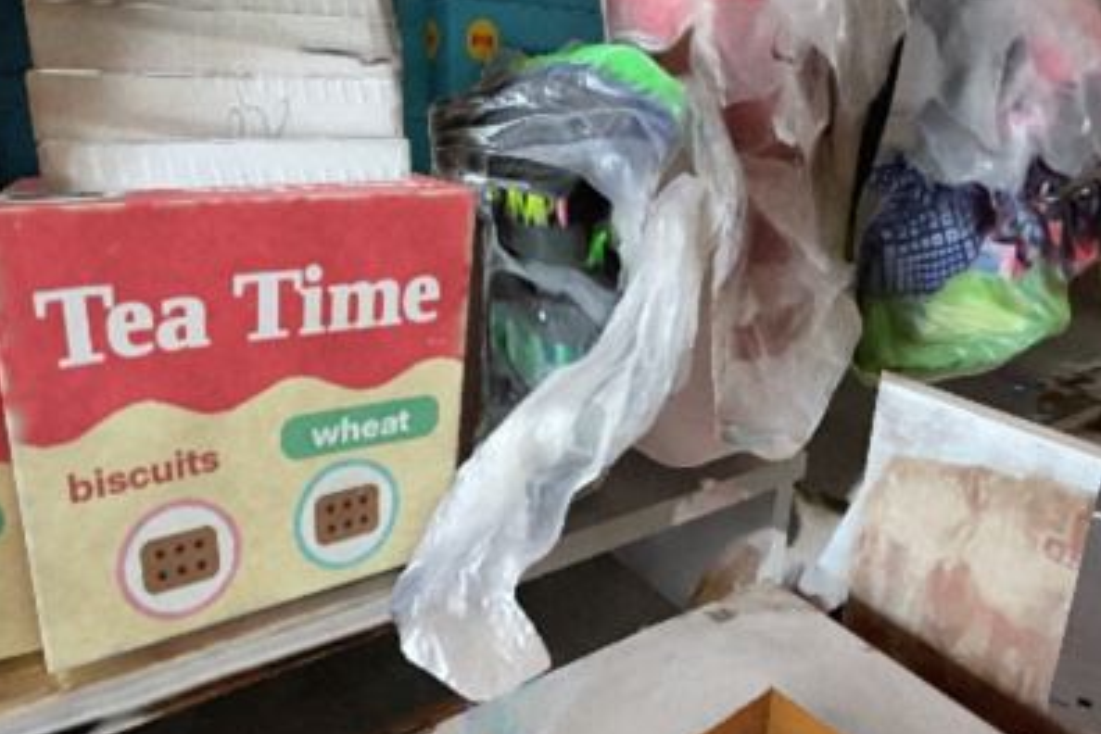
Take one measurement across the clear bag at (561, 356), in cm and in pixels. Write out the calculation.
Physical size ≈ 29.8 cm
Opposite edges: (534, 678), (588, 41)
Size in pixels = √((588 − 534)² + (678 − 41)²) = 639 px
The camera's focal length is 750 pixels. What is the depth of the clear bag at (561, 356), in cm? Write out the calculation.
Depth = focal length × physical size ÷ size in pixels = 750 × 29.8 ÷ 639 = 35.0 cm
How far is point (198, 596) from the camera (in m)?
0.310
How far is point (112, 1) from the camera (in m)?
0.290
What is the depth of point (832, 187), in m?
0.436
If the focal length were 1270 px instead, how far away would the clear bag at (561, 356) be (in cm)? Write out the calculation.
Depth = focal length × physical size ÷ size in pixels = 1270 × 29.8 ÷ 639 = 59.2 cm
